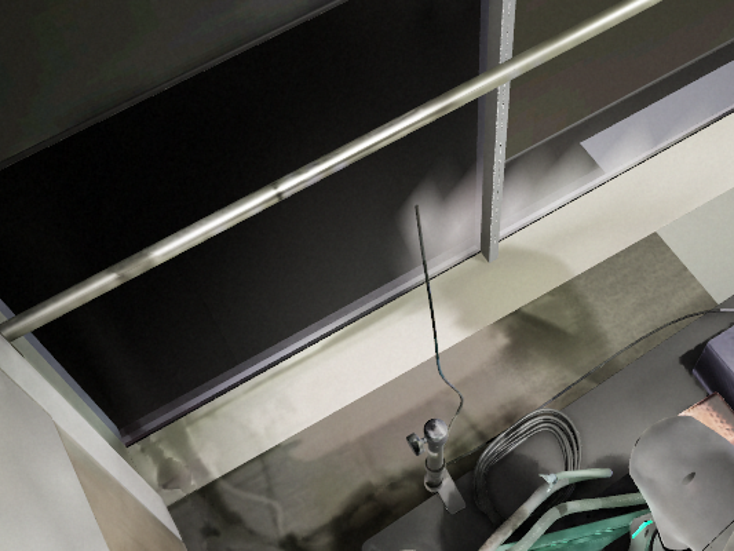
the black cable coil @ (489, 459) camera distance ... 148 centimetres
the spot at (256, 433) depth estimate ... 254 centimetres
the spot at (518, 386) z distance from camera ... 255 centimetres
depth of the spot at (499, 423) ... 250 centimetres
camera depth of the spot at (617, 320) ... 261 centimetres
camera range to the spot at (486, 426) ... 250 centimetres
